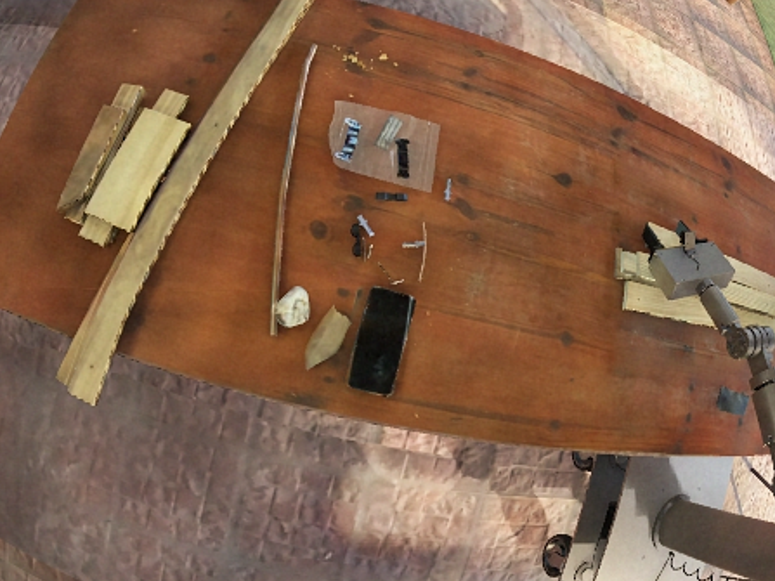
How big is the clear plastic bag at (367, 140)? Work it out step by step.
Real span ~ 18.0 cm
Edges: (329, 131), (434, 157)
Span in pixels = sqrt((434 - 329)**2 + (157 - 131)**2) = 108 px
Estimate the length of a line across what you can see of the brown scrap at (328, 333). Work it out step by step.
Real span ~ 8.5 cm
Edges: (313, 365), (339, 313)
Span in pixels = sqrt((339 - 313)**2 + (365 - 313)**2) = 58 px
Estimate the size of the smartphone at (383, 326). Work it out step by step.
Real span ~ 15.4 cm
Edges: (365, 391), (394, 291)
Span in pixels = sqrt((394 - 365)**2 + (391 - 291)**2) = 104 px
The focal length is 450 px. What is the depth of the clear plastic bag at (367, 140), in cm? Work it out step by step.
Depth = focal length * real span / span in pixels = 450 * 18.0 / 108 = 75.0 cm
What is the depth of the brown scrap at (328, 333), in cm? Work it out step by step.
Depth = focal length * real span / span in pixels = 450 * 8.5 / 58 = 65.9 cm
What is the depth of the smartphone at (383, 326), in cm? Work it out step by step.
Depth = focal length * real span / span in pixels = 450 * 15.4 / 104 = 66.6 cm
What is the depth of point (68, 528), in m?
1.131
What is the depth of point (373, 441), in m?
1.333
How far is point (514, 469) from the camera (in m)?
1.351
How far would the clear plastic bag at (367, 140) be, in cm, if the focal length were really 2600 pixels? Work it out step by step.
Depth = focal length * real span / span in pixels = 2600 * 18.0 / 108 = 433.3 cm
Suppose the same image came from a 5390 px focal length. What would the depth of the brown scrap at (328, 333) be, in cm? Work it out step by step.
Depth = focal length * real span / span in pixels = 5390 * 8.5 / 58 = 789.9 cm
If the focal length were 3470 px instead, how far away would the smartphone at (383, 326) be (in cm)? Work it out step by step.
Depth = focal length * real span / span in pixels = 3470 * 15.4 / 104 = 513.8 cm
